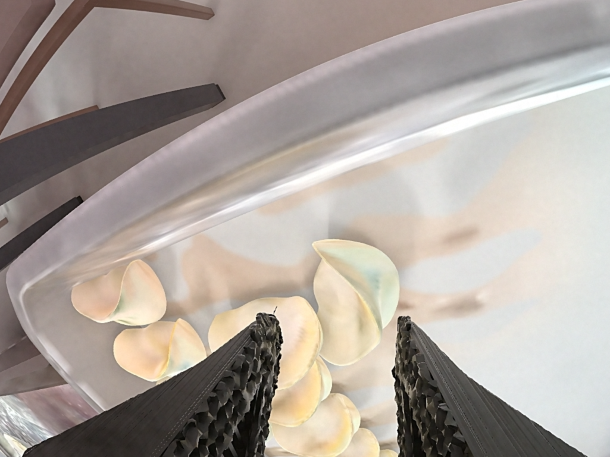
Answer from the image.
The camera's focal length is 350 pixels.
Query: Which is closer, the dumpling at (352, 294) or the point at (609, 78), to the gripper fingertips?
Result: Looks like the dumpling at (352, 294).
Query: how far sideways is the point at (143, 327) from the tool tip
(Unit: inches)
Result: My estimate is 4.2 in left.
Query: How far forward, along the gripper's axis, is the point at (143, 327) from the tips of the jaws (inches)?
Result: Around 1.6 in forward.
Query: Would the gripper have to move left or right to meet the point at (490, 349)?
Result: My answer: right.
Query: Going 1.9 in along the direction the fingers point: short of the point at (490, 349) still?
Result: No.
